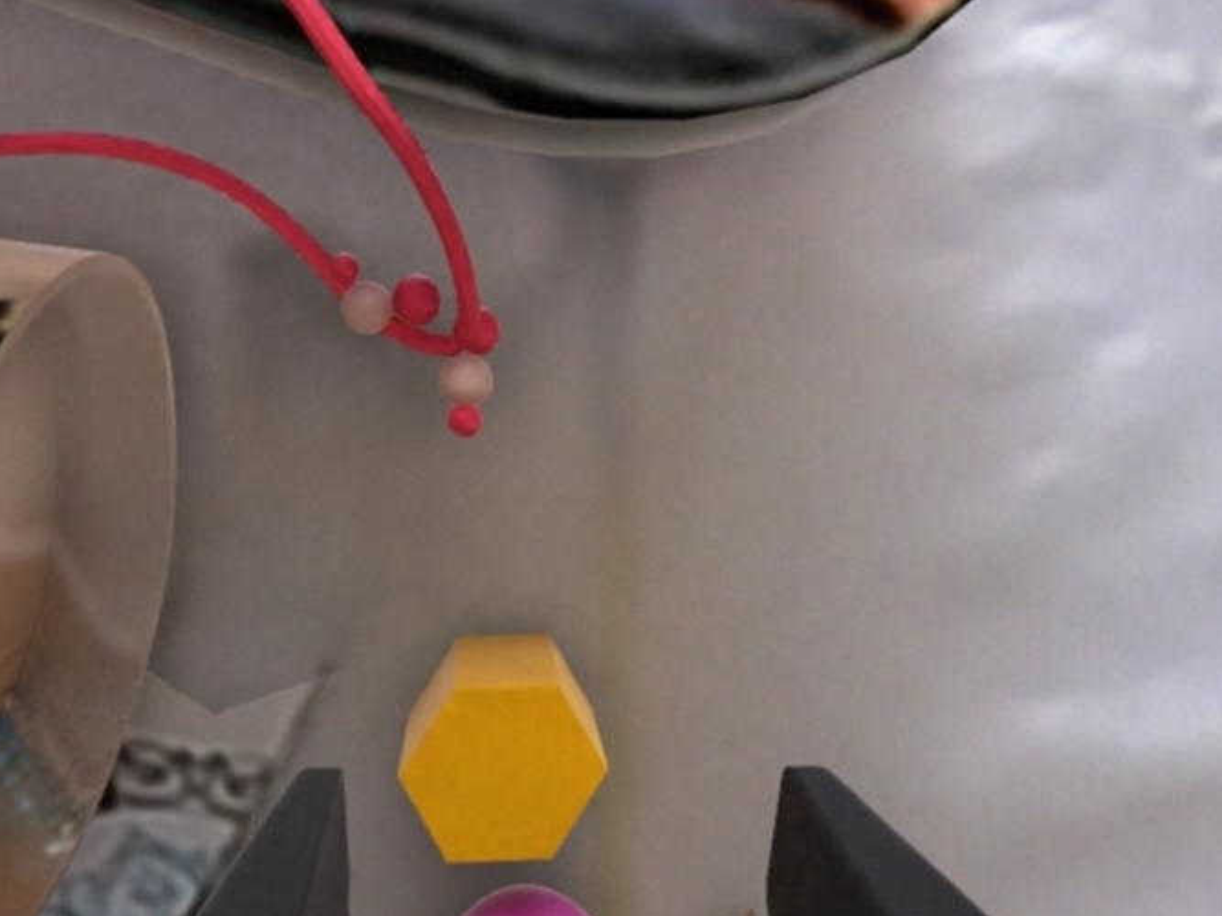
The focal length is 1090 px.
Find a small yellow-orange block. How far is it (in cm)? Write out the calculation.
Pixel: (521, 786)
Endpoints: (498, 636), (505, 860)
Span in pixels = sqrt((505 - 498)^2 + (860 - 636)^2) = 224 px
Physical span: about 2.5 cm
Depth = focal length * physical span / span in pixels = 1090 * 2.5 / 224 = 12.2 cm
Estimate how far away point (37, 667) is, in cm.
12.7
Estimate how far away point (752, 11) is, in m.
0.08
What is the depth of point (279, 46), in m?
0.08
